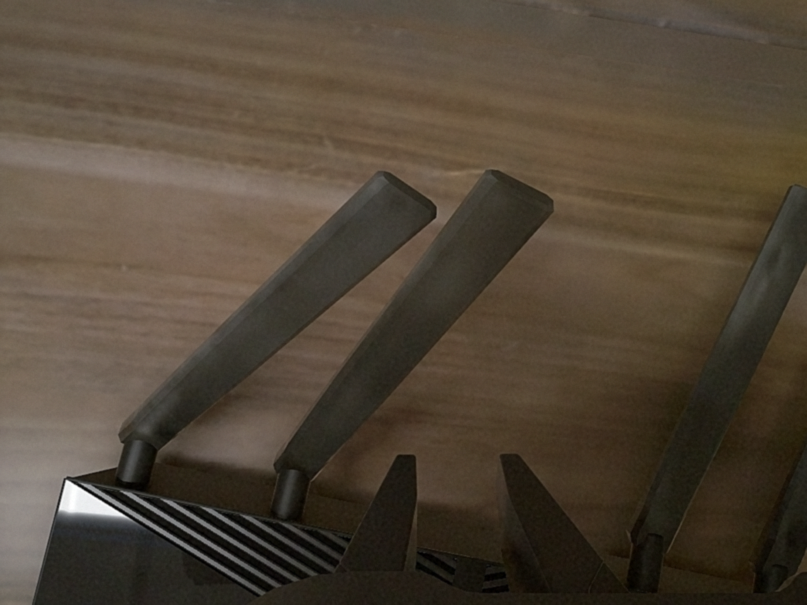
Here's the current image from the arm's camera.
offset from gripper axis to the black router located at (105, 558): left by 0.103 m and down by 0.069 m
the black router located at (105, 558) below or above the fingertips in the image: below
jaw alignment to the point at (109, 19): left by 0.125 m and up by 0.063 m
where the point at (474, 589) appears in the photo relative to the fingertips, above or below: below
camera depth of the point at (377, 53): 0.280 m
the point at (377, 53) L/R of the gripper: left
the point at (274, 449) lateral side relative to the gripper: left
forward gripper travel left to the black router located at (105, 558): 0.032 m
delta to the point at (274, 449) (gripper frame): left by 0.059 m, down by 0.071 m and forward by 0.082 m
